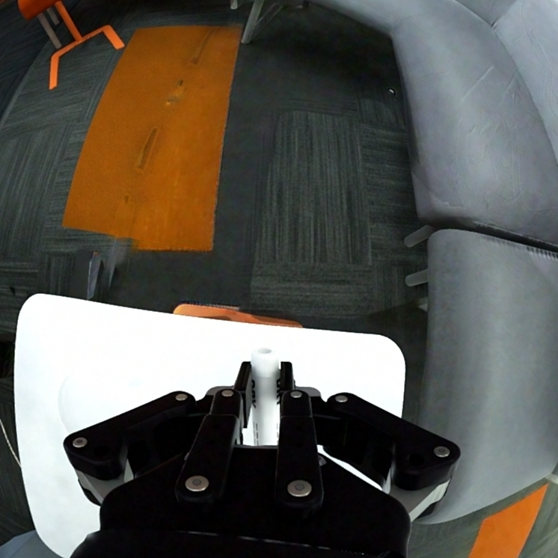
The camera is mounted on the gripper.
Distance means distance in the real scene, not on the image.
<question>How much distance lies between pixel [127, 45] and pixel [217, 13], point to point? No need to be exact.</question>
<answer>I get 51 centimeters.</answer>
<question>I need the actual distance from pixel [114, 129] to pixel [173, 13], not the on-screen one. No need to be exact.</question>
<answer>Close to 92 centimeters.</answer>
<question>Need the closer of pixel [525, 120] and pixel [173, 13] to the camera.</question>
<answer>It's pixel [525, 120].</answer>
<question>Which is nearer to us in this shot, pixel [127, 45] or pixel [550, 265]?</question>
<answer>Pixel [550, 265], by the look of it.</answer>
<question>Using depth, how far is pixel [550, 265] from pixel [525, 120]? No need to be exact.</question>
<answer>roughly 49 centimeters</answer>
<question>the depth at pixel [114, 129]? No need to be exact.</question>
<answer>93 centimeters, roughly.</answer>
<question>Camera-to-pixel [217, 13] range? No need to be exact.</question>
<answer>About 108 centimeters from the camera.</answer>
